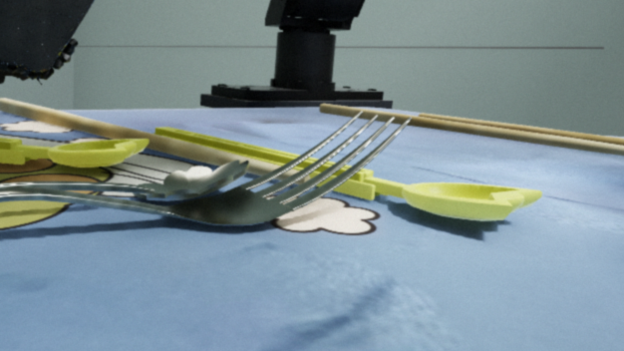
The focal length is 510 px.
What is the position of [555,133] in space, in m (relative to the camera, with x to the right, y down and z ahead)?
(0.135, -0.026, 0.320)

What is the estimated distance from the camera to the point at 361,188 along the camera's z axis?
14.4 centimetres

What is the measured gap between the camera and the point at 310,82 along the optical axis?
521 millimetres

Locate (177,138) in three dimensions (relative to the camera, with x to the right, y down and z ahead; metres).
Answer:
(-0.053, -0.015, 0.192)

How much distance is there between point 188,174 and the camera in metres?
0.138

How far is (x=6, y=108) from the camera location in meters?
0.254

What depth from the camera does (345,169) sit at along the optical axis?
5.90 inches

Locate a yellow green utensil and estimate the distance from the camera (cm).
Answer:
(430, 198), 12.6 cm

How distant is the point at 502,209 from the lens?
0.118 m

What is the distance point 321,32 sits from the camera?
1.724 feet

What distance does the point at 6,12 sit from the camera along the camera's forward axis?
0.278ft

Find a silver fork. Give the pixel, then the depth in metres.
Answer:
(228, 212), 0.116 metres
